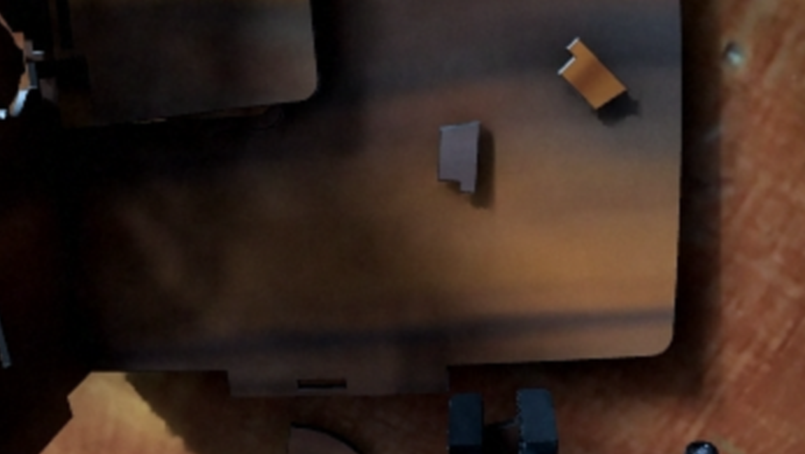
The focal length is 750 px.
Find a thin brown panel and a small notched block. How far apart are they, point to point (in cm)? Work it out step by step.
Thin brown panel: at (73, 115), depth: about 17.6 cm
Small notched block: at (599, 89), depth: about 17.3 cm
Offset across the image: about 13.2 cm
Depth offset = 17.6 - 17.3 = 0.3 cm
Distance = sqrt(offset across the image^2 + depth offset^2) = sqrt(13.2^2 + 0.3^2) = 13.2 cm
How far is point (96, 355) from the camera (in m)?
0.205
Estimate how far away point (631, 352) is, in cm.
19.8
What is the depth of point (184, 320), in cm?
20.0
